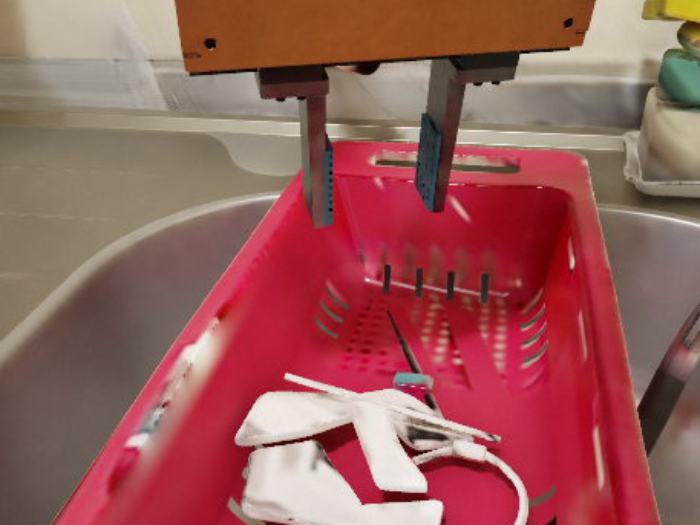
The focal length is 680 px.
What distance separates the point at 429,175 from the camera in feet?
1.023

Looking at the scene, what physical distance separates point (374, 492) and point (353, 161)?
237mm

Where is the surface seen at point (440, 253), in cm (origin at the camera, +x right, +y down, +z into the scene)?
(6.1, -0.6, 45.9)

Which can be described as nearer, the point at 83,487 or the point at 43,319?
the point at 83,487

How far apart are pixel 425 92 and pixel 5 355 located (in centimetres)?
36.4

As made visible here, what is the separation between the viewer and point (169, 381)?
29.2cm

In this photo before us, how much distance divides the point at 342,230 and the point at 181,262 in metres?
0.110

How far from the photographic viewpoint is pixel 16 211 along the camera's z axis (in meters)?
0.470

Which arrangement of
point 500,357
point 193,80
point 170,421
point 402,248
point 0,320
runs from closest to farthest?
point 170,421 < point 0,320 < point 500,357 < point 402,248 < point 193,80

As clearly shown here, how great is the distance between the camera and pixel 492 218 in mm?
443

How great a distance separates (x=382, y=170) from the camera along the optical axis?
1.522 ft

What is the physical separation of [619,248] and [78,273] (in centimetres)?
34.2

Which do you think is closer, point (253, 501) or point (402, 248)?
point (253, 501)

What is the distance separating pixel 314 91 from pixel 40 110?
1.467ft

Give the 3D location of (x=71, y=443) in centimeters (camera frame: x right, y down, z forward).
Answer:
(-15.2, 9.8, 38.2)

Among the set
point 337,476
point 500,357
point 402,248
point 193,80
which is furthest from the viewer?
point 193,80

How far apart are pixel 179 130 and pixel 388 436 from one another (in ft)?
1.222

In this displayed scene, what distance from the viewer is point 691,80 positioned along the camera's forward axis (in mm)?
423

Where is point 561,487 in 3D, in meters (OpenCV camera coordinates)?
(0.092, 0.097, 0.296)

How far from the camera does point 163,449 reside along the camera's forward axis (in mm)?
274

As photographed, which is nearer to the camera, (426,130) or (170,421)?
(170,421)

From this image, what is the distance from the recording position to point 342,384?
0.389m

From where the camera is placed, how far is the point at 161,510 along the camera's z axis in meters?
0.267
